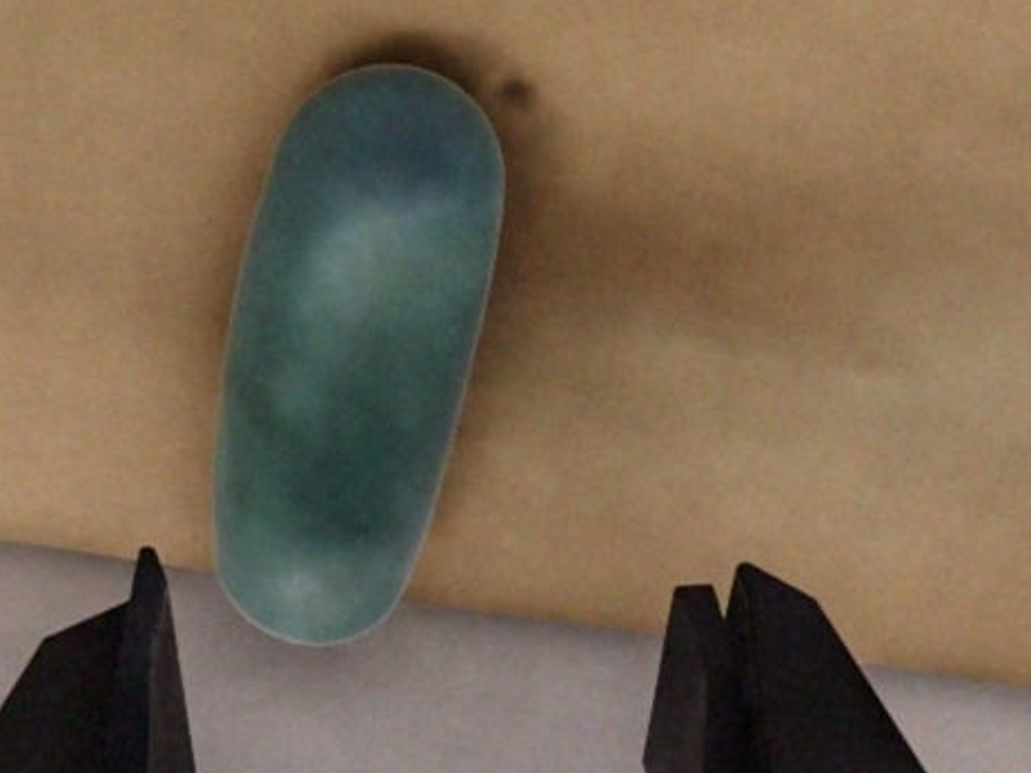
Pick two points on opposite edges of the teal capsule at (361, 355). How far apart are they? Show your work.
Actual size ≈ 2.3 cm
Opposite edges: (229, 327), (467, 378)
Apparent size = sqrt((467 - 229)^2 + (378 - 327)^2) = 243 px
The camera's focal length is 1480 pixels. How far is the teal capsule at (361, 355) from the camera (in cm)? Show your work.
Depth = focal length * actual size / apparent size = 1480 * 2.3 / 243 = 14.0 cm
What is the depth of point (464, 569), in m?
0.188
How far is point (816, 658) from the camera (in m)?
0.102
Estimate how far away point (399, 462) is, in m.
0.144
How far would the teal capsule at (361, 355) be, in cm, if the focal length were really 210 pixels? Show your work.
Depth = focal length * actual size / apparent size = 210 * 2.3 / 243 = 2.0 cm
